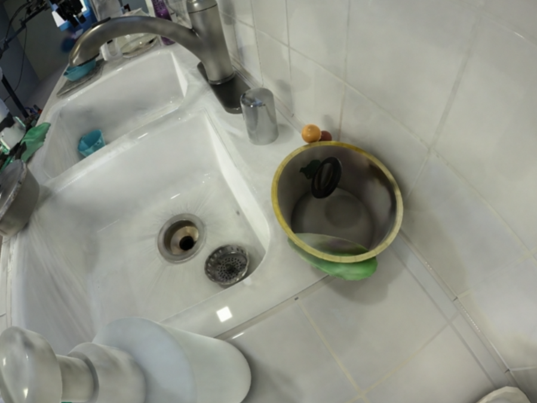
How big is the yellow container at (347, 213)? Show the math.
Physical span: about 12.1 cm
Opposite edges: (275, 172), (393, 239)
Apparent span = sqrt((393 - 275)^2 + (239 - 172)^2) = 136 px
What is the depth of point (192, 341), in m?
0.123
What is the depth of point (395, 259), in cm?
25.1
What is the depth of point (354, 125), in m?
0.260
